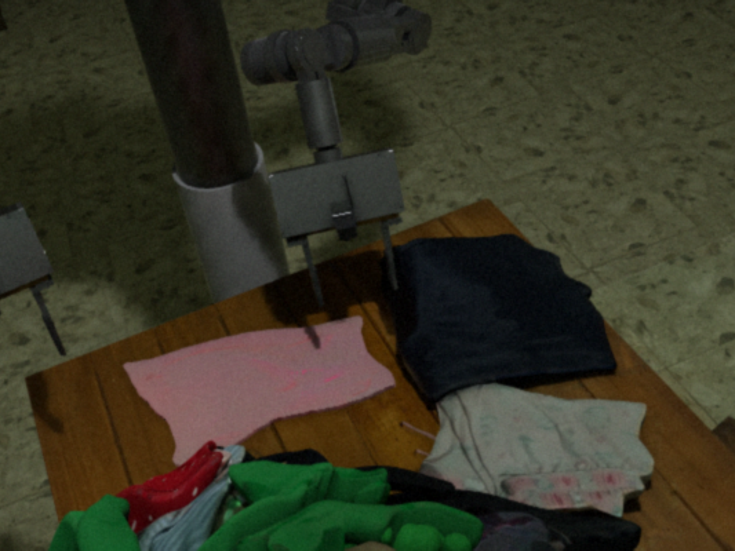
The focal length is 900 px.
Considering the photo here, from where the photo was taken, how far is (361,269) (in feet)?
4.655

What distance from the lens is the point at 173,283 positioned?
8.795 ft

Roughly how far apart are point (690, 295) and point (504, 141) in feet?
2.934

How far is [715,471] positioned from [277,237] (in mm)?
863

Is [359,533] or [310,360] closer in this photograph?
[359,533]

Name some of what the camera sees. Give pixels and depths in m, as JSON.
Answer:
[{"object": "folded white patterned shorts", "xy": [596, 466], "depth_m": 1.059}, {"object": "pink shirt", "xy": [203, 379], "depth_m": 1.271}, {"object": "folded navy garment", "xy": [512, 289], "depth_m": 1.282}, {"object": "red polka dot garment", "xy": [181, 489], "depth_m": 0.740}]

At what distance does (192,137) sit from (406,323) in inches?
18.28

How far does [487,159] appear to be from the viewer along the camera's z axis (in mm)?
2967

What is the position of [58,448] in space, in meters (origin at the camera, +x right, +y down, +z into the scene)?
(-0.419, 0.235, 1.222)

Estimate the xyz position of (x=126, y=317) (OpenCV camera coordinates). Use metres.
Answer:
(-0.695, 0.121, 2.593)

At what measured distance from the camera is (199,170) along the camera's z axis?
1477mm

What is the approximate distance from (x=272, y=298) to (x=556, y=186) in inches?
64.63

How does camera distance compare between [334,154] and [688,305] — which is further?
[688,305]

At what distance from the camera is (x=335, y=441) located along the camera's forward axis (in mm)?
1180

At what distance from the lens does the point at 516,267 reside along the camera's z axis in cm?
131.5

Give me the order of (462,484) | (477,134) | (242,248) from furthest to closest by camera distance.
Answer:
1. (477,134)
2. (242,248)
3. (462,484)

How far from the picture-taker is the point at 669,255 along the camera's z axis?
2544mm

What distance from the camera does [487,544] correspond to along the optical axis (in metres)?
0.778
